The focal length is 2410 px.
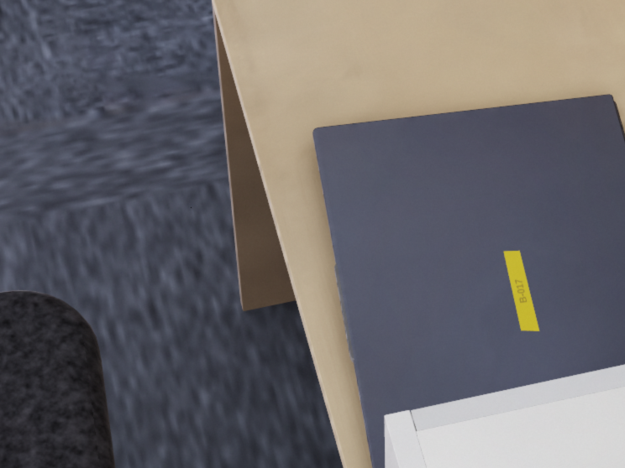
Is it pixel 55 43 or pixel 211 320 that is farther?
pixel 55 43

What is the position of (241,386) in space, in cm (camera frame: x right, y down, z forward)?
(-7.9, 16.9, 266.8)

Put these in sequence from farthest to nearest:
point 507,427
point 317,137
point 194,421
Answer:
1. point 194,421
2. point 317,137
3. point 507,427

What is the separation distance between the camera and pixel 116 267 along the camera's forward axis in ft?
9.099

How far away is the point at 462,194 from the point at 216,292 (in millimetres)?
933

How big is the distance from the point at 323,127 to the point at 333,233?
105mm

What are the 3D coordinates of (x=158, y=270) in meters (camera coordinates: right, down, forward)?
(-0.177, 0.042, 2.768)

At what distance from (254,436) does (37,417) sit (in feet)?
1.839

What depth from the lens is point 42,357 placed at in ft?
7.012

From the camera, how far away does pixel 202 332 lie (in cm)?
271.4

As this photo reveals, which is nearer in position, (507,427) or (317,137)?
(507,427)

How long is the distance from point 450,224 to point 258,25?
0.277 metres

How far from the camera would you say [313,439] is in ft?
8.606

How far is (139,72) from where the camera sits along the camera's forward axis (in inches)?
116.20

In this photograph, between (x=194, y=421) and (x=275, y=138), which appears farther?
(x=194, y=421)

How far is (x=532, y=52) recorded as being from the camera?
1.966 m

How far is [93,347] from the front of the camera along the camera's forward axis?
2.159 meters

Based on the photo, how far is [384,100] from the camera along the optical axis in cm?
194.0

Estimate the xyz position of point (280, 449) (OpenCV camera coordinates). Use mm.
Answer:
(-35, 235, 2616)

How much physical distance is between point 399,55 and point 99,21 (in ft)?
3.598

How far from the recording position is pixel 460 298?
1.787 meters

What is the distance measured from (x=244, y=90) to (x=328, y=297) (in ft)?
0.717

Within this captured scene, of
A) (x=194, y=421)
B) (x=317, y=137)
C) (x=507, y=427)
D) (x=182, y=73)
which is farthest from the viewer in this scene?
(x=182, y=73)
